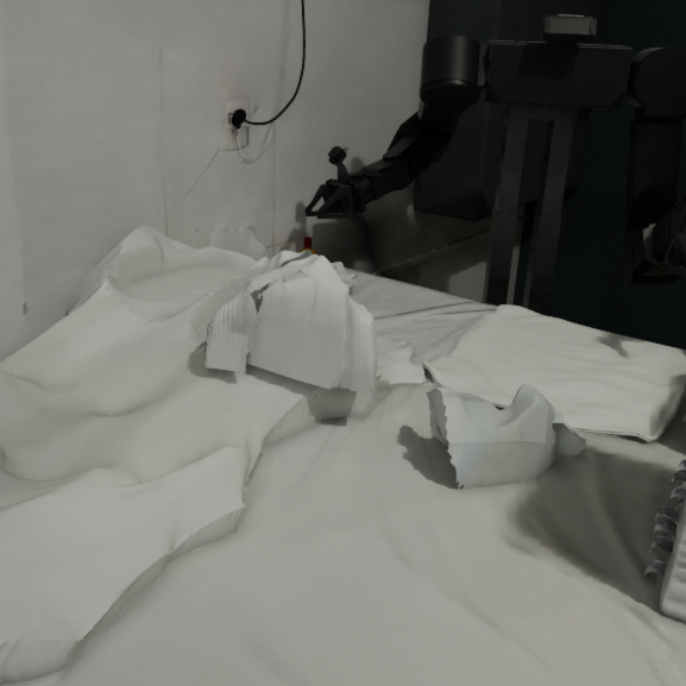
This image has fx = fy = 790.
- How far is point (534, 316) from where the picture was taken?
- 155.7 centimeters
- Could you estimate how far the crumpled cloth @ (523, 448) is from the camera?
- 99.4 centimeters
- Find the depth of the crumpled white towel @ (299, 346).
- 102.9 centimeters
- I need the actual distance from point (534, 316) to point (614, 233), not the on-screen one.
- 127.3 centimeters
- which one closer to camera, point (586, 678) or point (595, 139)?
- point (586, 678)
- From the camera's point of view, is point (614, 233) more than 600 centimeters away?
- no
